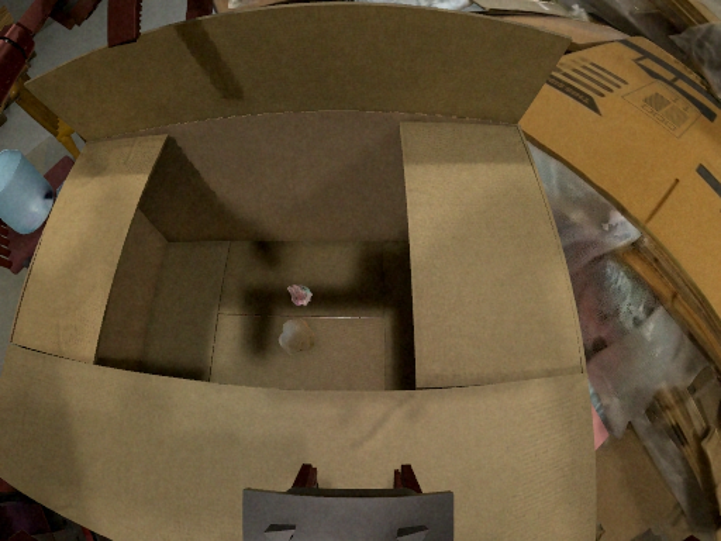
Along the gripper's pointing direction, the small whitish wad at (296, 341) lies ahead of the fingertips by 30 cm.
Along the gripper's pointing direction, the surface at (558, 469) lies ahead of the fingertips by 5 cm.
Along the gripper's pointing direction, the surface at (255, 451) lies ahead of the fingertips by 5 cm.
Along the gripper's pointing direction, the surface at (85, 514) lies ahead of the fingertips by 2 cm.
Relative to the end effector, the small whitish wad at (296, 341) falls on the left.
Aligning the TCP with the surface at (85, 514) requires a shift to the left.
